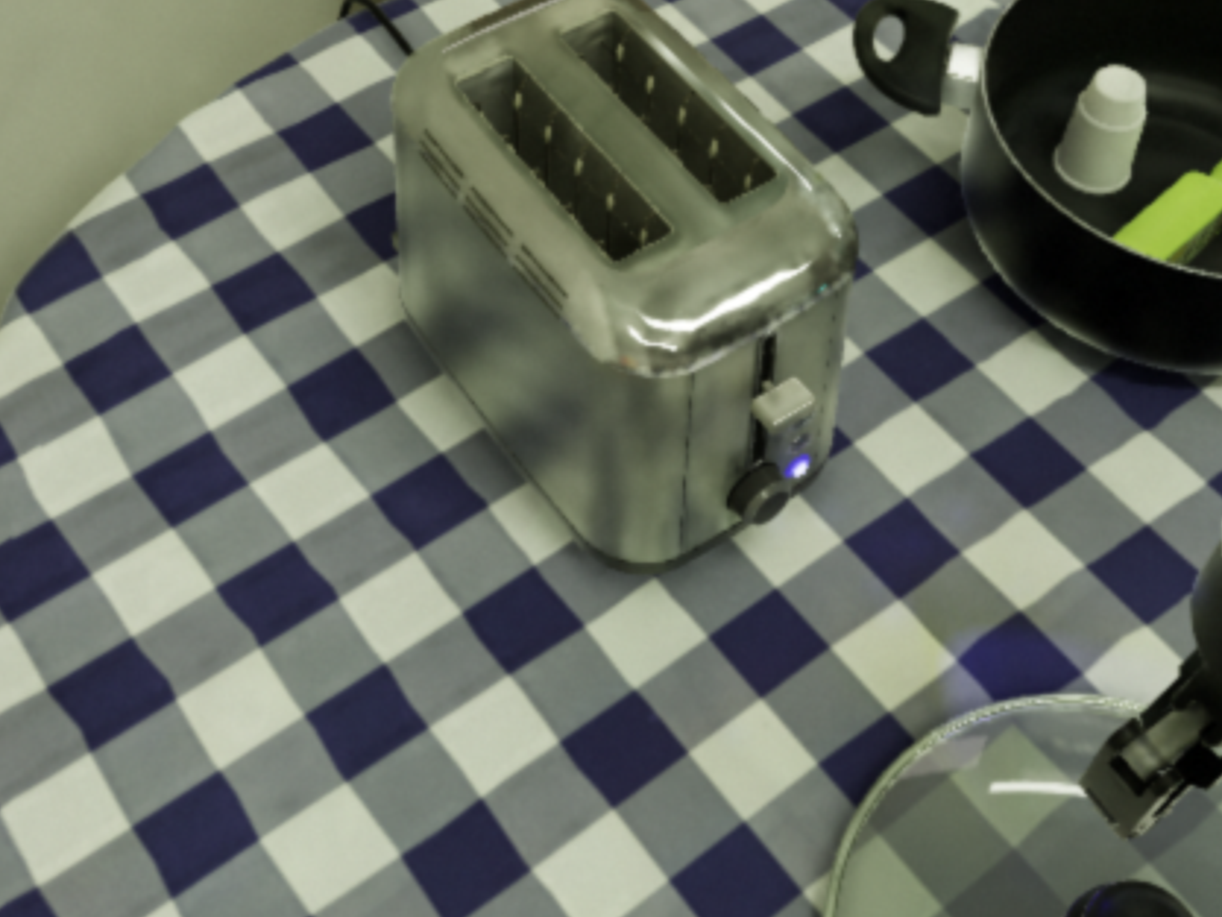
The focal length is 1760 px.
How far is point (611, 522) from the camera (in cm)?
82.2
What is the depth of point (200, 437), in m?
0.902
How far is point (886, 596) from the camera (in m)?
0.855
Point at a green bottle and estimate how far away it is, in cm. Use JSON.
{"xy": [1161, 229], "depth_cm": 95.2}
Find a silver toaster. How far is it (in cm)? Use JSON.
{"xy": [587, 297], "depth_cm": 73.8}
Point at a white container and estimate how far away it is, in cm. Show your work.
Location: (1115, 142)
Endpoints: (1084, 189), (1125, 67)
Span in pixels = √((1125 − 1084)² + (189 − 67)²) = 129 px
True span ≈ 7.7 cm
Distance from the camera = focal length × true span / span in pixels = 1760 × 7.7 / 129 = 105.1 cm
